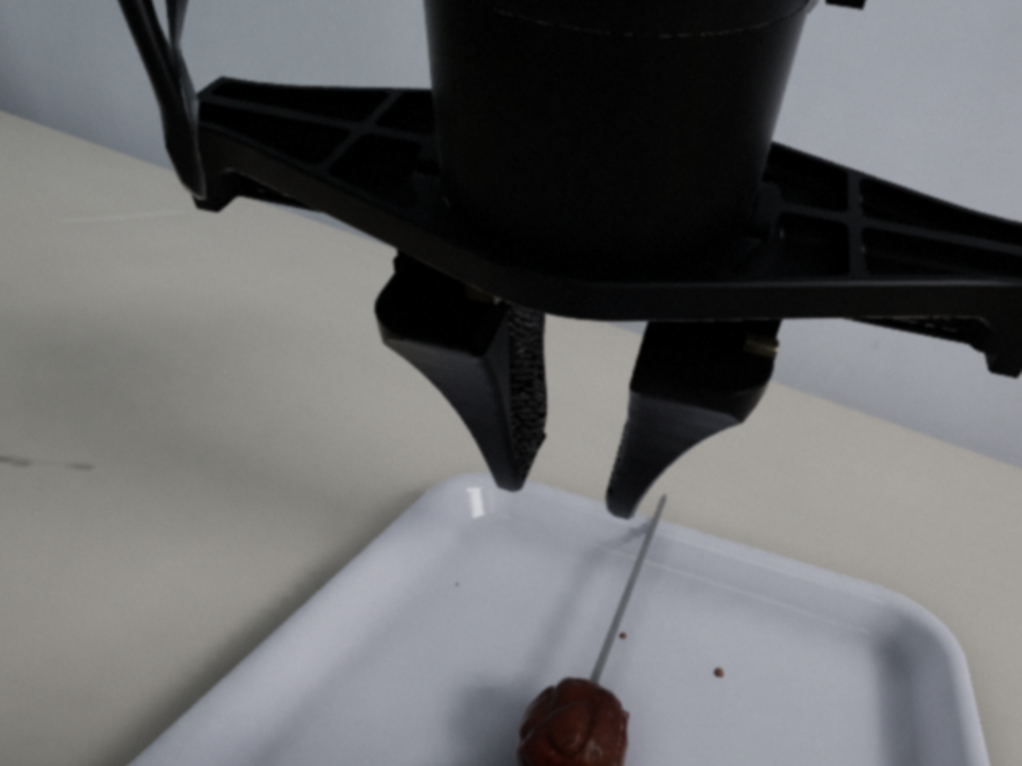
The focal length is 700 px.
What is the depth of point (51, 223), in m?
0.567
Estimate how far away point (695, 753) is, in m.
0.192
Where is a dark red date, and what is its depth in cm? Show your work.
Pixel: (589, 737)
Endpoints: (525, 708), (624, 763)
Size in pixels = √((624 − 525)² + (763 − 708)²) = 113 px
True size ≈ 2.7 cm
Distance = focal length × true size / size in pixels = 700 × 2.7 / 113 = 16.7 cm
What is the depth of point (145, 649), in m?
0.202
